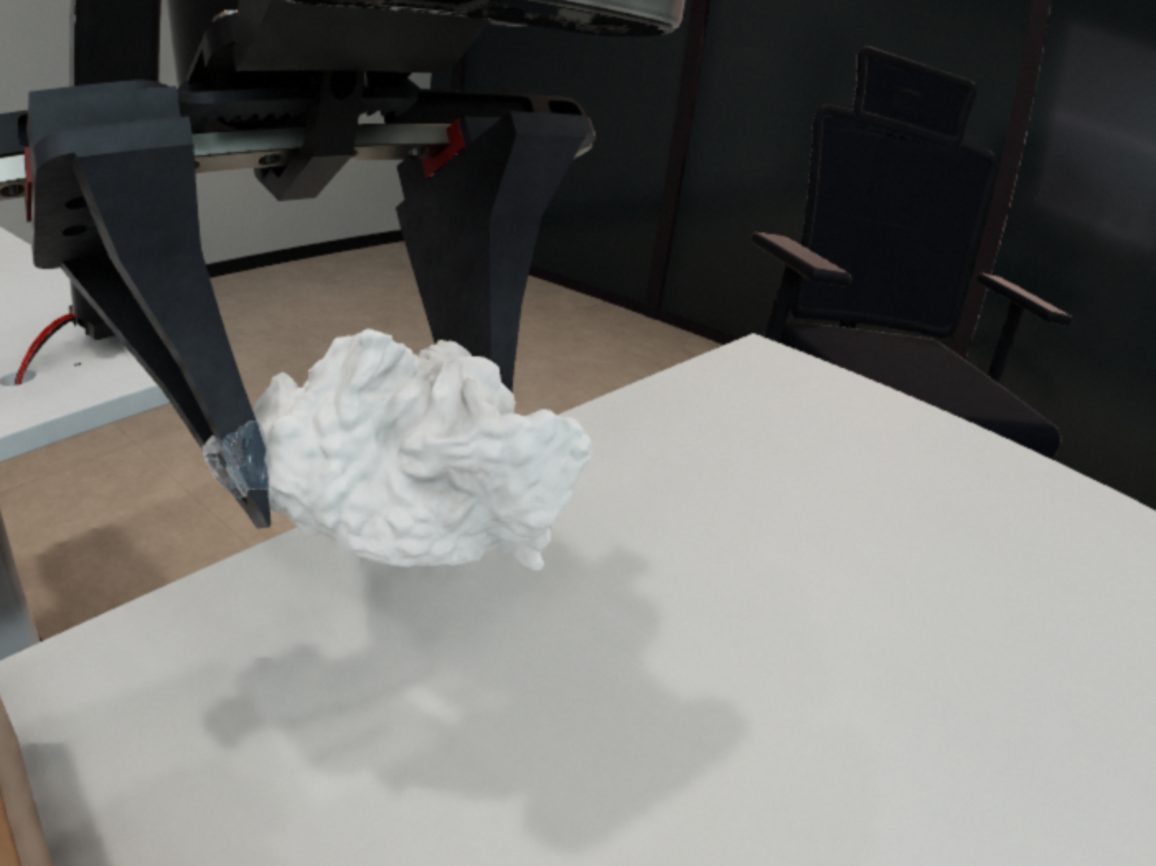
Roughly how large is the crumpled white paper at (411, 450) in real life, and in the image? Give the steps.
True size ≈ 7.1 cm
Endpoints: (262, 394), (563, 508)
Apparent size = √((563 − 262)² + (508 − 394)²) = 322 px
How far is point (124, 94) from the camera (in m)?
0.12
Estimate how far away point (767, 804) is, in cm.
22.8
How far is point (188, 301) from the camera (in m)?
0.14
